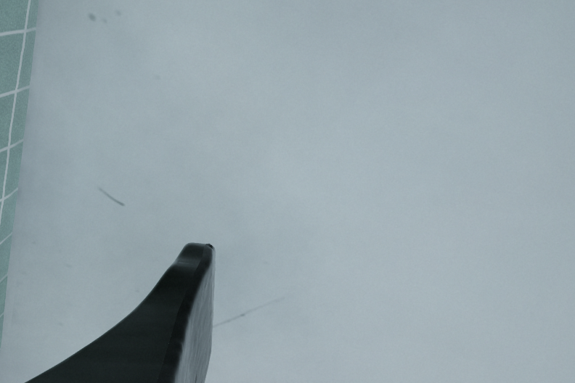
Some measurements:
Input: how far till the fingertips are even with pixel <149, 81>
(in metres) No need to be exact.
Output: 0.30 metres
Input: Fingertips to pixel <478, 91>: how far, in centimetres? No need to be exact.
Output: 29 centimetres
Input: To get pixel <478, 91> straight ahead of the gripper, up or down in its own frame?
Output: down
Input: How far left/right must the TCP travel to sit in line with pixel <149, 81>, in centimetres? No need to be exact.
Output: left 12 centimetres
